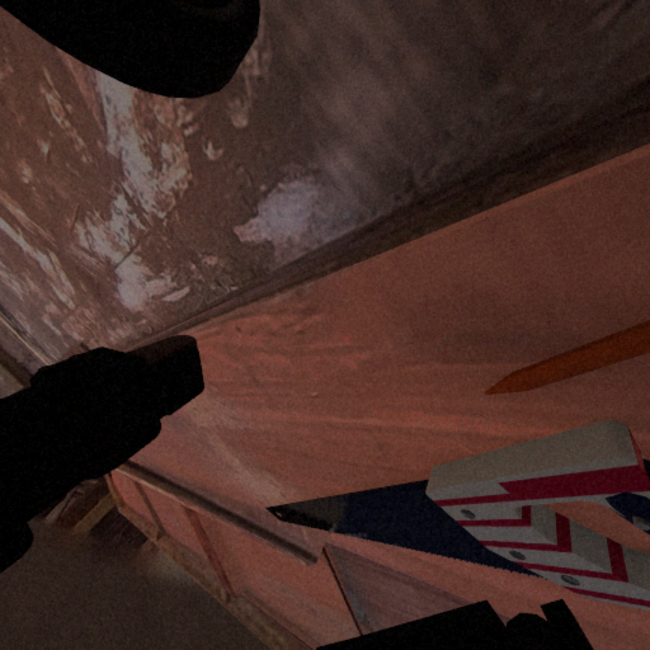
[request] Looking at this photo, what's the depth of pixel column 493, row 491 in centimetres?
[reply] 16.7
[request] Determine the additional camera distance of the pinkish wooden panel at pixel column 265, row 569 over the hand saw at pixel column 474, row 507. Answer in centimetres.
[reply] 52.4
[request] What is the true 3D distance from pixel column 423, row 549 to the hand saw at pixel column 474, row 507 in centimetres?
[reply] 14.0
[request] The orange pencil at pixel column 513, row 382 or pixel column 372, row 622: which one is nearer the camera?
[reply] orange pencil at pixel column 513, row 382
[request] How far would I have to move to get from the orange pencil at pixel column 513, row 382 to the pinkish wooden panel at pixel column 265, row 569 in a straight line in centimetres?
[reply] 84.1
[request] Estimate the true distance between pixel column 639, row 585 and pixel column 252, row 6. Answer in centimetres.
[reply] 40.7
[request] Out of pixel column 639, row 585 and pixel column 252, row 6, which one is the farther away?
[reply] pixel column 252, row 6
